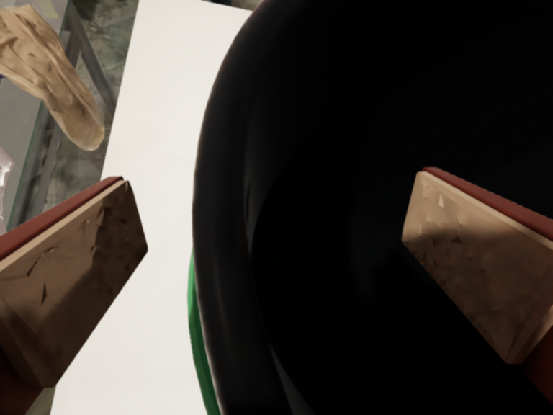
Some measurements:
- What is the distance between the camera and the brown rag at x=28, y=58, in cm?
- 32.8 cm
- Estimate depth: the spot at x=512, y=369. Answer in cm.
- 16.8 cm
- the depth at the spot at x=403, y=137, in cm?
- 21.2 cm
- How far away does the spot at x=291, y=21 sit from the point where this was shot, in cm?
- 7.9 cm
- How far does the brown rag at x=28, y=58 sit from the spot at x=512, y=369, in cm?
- 57.5 cm
